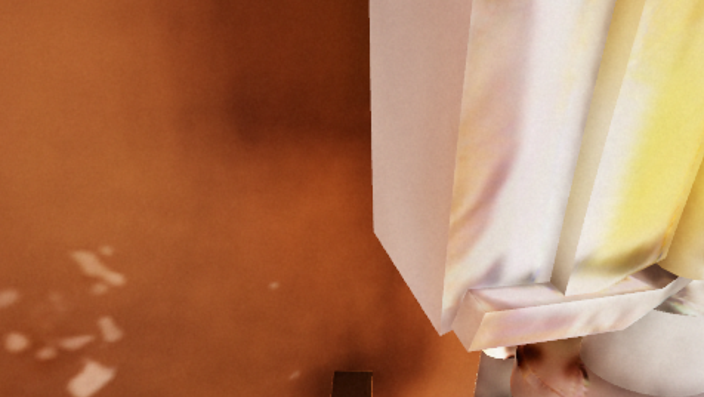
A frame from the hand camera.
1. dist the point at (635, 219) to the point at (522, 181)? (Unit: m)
0.018
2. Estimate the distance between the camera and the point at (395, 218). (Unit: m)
0.063
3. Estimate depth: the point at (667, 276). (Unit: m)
0.071
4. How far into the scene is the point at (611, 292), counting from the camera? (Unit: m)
0.064
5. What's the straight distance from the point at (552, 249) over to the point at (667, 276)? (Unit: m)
0.024
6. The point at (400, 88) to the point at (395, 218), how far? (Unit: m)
0.015
